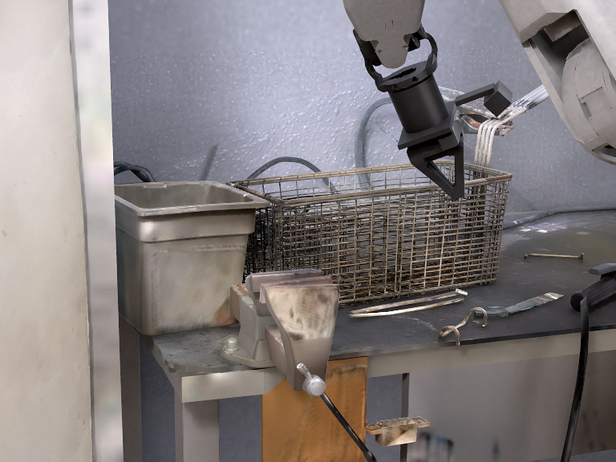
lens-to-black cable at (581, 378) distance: 1.53 m
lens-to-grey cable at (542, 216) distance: 2.17 m
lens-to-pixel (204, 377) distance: 1.41 m
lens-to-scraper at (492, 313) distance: 1.60 m
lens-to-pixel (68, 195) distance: 1.32 m
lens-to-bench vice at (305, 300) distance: 1.33 m
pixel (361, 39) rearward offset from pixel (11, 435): 0.19 m
